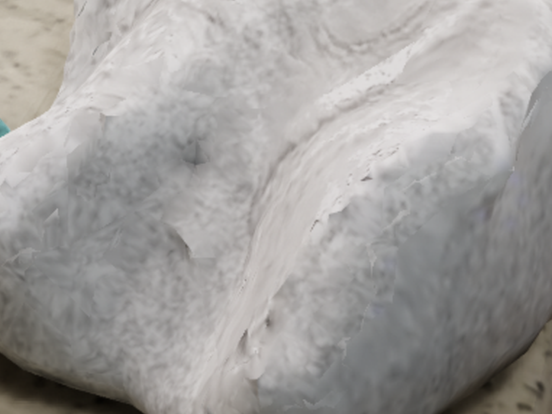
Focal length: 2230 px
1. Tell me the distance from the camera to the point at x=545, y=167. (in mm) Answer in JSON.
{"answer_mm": 433}
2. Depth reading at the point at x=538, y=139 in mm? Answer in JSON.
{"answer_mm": 428}
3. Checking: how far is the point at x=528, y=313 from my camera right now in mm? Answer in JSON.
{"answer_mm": 439}
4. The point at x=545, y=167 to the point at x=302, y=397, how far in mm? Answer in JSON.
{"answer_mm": 69}
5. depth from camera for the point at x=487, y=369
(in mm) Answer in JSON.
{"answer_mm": 437}
